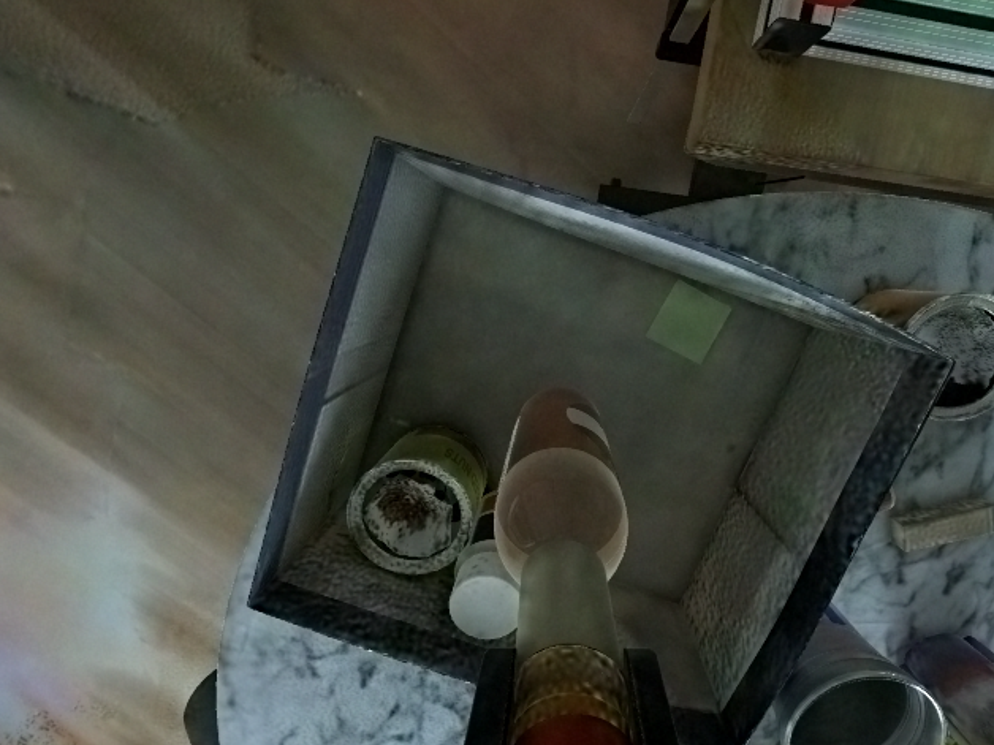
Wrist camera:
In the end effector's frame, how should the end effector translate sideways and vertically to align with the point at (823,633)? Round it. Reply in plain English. The sideways and vertical offset from the gripper's axis to the point at (823,633) is 17 centimeters to the right and 15 centimeters down.
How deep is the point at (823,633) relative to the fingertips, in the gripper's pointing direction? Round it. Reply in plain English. Ignoring sideways offset, the point at (823,633) is ahead of the fingertips along the tool axis by 15 centimeters.
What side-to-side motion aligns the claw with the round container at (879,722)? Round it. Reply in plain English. For the fingers to line up with the round container at (879,722), the hand should shift 21 centimeters to the right.
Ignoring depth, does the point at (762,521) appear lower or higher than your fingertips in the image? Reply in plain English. In the image, the point at (762,521) appears higher than the fingertips.
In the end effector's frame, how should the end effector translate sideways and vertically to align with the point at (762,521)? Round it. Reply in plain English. Aligning the claw with the point at (762,521) in the tool frame takes 15 centimeters to the right and 9 centimeters down.
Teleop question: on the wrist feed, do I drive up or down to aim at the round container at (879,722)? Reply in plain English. In this camera frame, the fingers aim at the round container at (879,722) once they move down.
